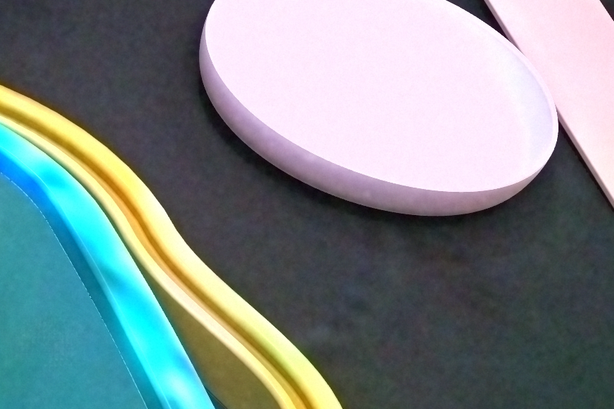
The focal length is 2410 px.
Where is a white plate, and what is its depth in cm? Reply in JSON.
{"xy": [280, 54], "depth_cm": 66.9}
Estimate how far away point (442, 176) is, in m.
0.647
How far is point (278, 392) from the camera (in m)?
0.370
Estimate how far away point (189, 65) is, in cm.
65.6
